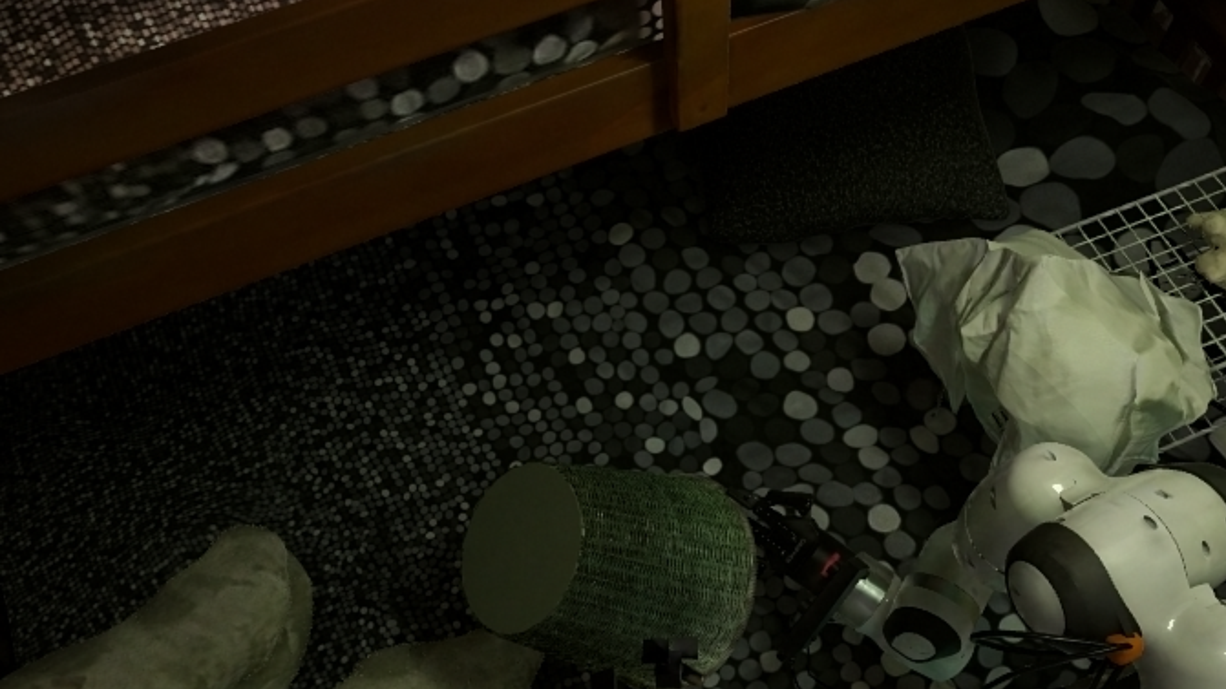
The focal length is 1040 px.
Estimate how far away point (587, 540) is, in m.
1.084
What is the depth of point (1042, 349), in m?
1.106
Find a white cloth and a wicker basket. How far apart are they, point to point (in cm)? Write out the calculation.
White cloth: at (1089, 333), depth ≈ 110.2 cm
Wicker basket: at (570, 538), depth ≈ 108.8 cm
Gap across the image ≈ 59.2 cm
Depth gap = 110.2 - 108.8 = 1.4 cm
Straight-line distance = sqrt(gap across the image^2 + depth gap^2) = sqrt(59.2^2 + 1.4^2) = 59.2 cm
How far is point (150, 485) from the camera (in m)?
1.483
